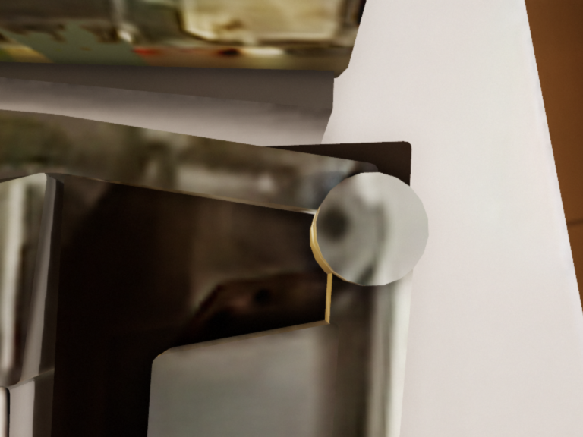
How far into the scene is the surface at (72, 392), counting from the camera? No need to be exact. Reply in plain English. The distance between the camera and the surface at (72, 392) comes out to 10 cm.
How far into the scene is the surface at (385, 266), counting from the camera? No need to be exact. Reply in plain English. The distance between the camera and the surface at (385, 266) comes out to 8 cm.
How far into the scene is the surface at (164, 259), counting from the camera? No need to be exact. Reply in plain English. The distance between the camera and the surface at (164, 259) comes out to 10 cm.
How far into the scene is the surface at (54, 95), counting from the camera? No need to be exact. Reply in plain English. The distance between the camera and the surface at (54, 95) comes out to 12 cm.
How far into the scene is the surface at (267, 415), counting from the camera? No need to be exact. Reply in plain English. The distance between the camera and the surface at (267, 415) comes out to 9 cm.
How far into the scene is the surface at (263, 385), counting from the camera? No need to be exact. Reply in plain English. The distance between the camera and the surface at (263, 385) comes out to 9 cm.
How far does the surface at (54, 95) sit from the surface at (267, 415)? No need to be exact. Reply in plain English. Going straight from the surface at (267, 415) to the surface at (54, 95) covers 6 cm.
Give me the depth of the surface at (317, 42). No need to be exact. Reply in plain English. The surface at (317, 42) lies at roughly 11 cm from the camera.
